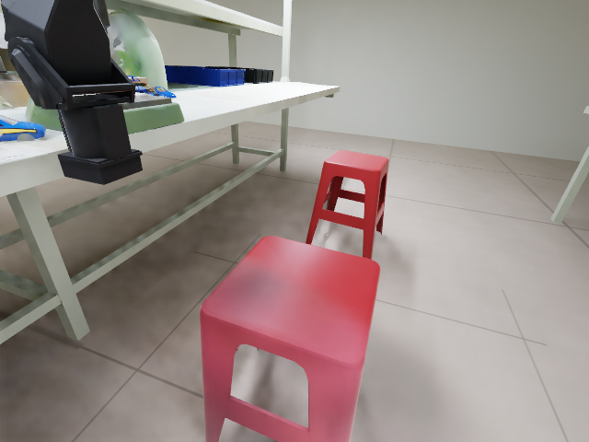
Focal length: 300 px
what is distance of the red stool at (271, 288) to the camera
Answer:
0.589 meters
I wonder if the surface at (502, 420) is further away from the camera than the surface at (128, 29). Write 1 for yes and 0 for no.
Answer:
0
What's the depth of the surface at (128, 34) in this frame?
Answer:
1.079 meters
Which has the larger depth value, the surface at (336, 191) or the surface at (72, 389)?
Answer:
the surface at (336, 191)
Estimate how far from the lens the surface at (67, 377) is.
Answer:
0.873 meters
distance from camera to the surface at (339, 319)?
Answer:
0.526 meters
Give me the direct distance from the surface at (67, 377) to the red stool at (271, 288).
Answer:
0.758 meters
